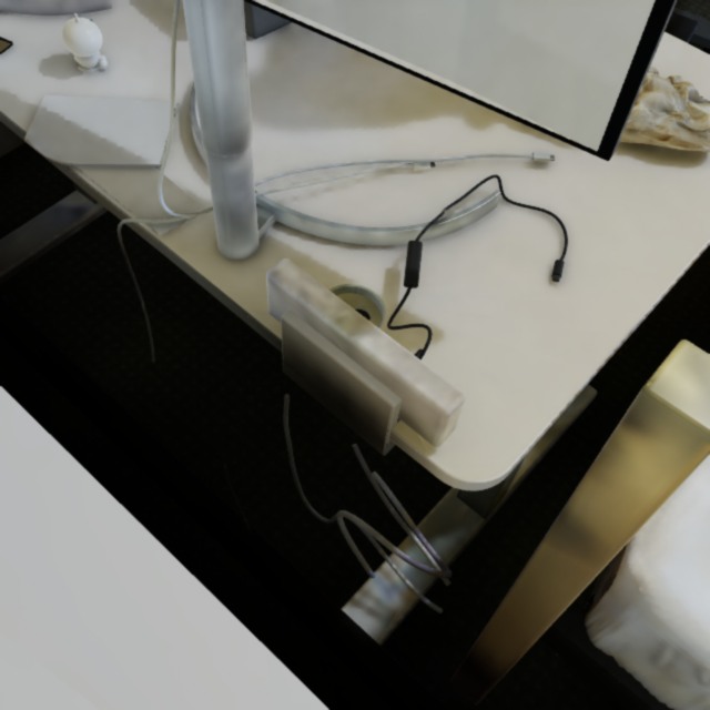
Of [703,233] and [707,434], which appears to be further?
[703,233]

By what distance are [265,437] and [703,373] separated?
3.807ft

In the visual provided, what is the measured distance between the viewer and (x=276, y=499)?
1.534 m

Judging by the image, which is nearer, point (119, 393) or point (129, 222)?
point (129, 222)

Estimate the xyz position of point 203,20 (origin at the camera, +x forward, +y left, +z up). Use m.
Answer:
(0.599, 0.115, 0.254)

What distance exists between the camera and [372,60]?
3.359 feet

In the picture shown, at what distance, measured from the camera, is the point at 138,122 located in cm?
93.0

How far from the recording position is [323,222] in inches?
33.01

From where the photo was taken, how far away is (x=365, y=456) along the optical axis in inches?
62.74

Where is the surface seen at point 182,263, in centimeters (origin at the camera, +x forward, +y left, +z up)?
(83.1, 18.1, 9.6)

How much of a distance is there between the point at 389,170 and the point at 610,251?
0.868 feet

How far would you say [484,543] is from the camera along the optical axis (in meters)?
1.507

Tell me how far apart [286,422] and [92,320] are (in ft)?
2.104

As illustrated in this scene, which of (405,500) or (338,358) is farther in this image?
(405,500)

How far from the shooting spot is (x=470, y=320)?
31.69 inches

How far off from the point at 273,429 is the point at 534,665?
66.1cm

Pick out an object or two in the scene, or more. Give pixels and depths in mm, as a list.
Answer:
- white power strip (366, 363): 706 mm
- flat white sheet (101, 134): 916 mm
- white cable (424, 165): 911 mm
- black cable (415, 249): 803 mm

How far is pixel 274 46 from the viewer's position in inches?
40.54
